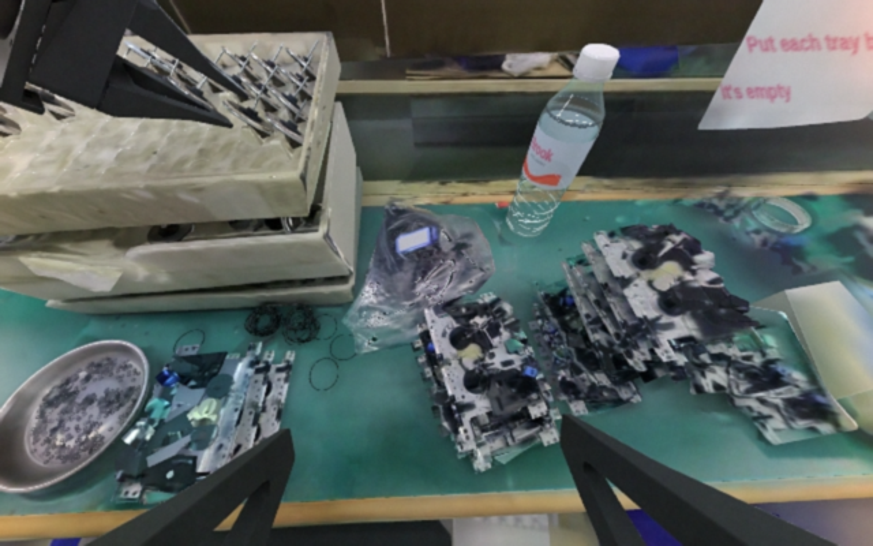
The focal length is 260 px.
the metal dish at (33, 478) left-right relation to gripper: left
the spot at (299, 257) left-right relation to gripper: left
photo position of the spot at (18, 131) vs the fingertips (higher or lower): higher
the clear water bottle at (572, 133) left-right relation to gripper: right
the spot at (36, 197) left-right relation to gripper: left
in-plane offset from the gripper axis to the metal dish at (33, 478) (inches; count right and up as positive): [-14.0, -6.1]
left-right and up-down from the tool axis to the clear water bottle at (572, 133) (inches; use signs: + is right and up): [5.6, 6.1]
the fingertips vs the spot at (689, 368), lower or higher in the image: lower
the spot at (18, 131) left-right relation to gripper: left
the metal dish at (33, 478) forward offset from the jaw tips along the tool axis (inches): 4.8
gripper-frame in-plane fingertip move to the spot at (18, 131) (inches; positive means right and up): [-14.6, 5.9]
